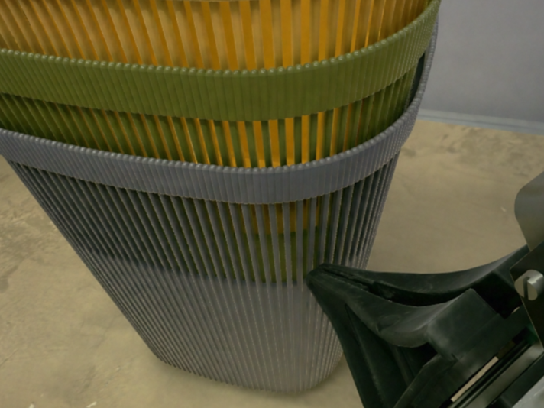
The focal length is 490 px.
1. Estimate the true distance between the grey container near x=177, y=331 and the green basket near x=41, y=72.
0.236 m
2. The grey container near x=177, y=331 closer than 0.5 m to the lens? (yes/no)
Yes
3. For this image, determine the depth of the spot at pixel x=26, y=239.
0.569 m
4. Along the viewing direction, how far away is the spot at pixel x=367, y=239?
0.280 m
